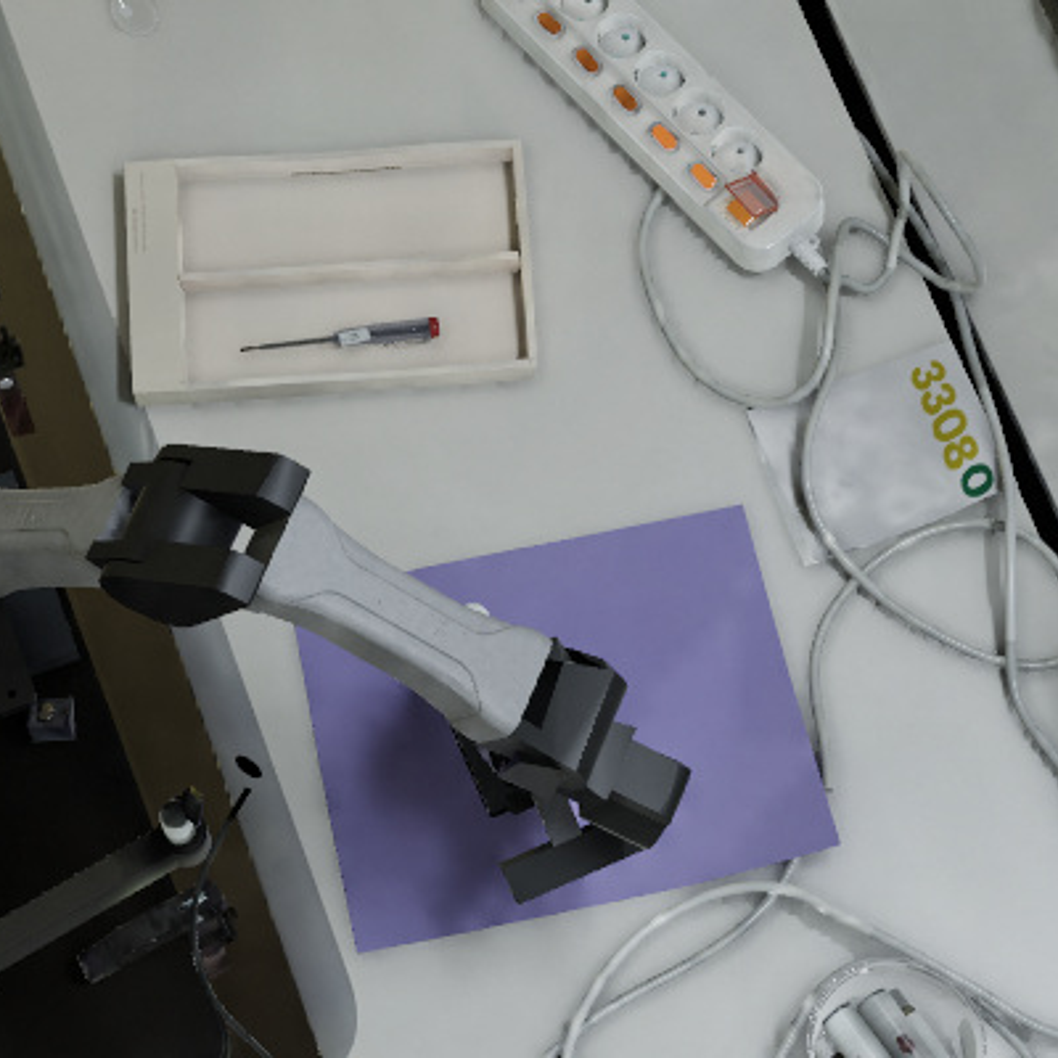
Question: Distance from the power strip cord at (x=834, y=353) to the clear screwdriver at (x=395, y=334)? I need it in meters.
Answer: 0.31 metres

